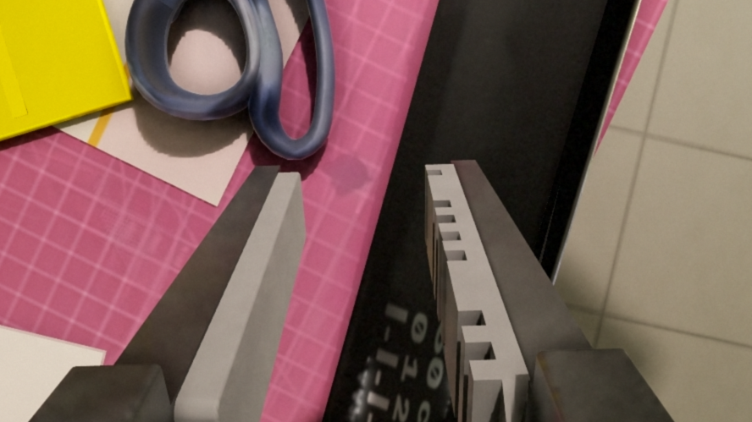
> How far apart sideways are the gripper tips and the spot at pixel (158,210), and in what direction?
Left 0.071 metres.
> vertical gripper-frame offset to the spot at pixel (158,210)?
Down 0.044 metres.
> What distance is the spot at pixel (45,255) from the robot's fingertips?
0.150 metres.
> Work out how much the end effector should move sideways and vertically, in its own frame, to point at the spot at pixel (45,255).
Left 0.109 metres / down 0.059 metres.
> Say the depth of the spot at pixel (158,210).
0.178 metres.
